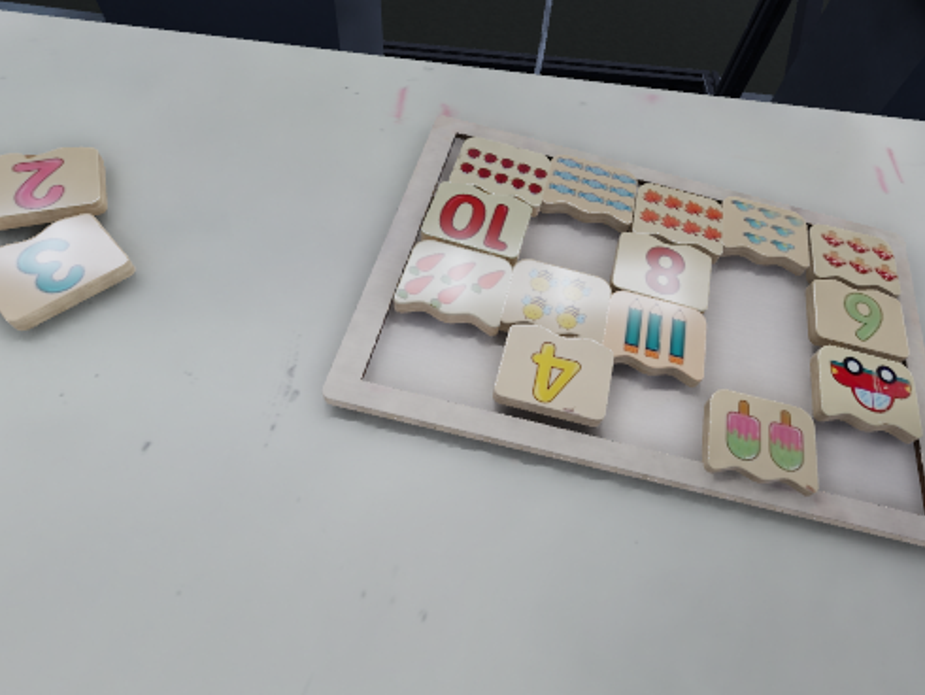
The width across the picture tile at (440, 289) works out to 0.035 meters.
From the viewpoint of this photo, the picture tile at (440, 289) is 0.207 meters away.
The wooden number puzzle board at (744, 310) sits 0.232 meters from the camera.
